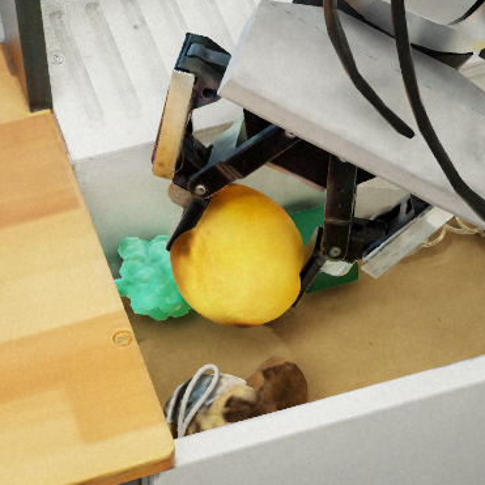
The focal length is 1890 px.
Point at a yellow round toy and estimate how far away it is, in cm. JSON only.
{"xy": [232, 264], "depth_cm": 85.3}
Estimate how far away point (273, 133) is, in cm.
81.2
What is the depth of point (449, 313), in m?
0.934
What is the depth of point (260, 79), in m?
0.695
